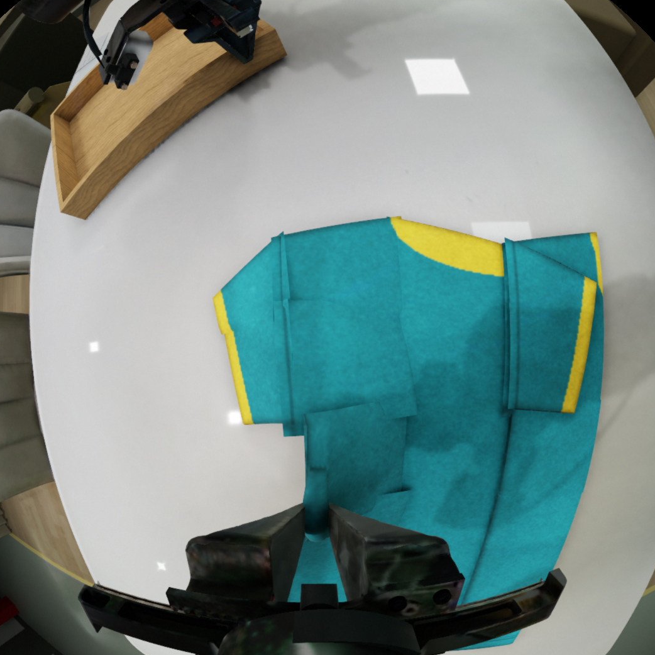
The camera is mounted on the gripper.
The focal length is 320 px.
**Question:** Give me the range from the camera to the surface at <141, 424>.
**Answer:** 10.2 inches

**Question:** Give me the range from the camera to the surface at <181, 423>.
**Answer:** 9.9 inches

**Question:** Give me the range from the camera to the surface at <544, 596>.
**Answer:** 2.5 inches

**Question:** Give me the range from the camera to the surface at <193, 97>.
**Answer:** 9.2 inches

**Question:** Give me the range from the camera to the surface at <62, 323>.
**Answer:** 11.3 inches

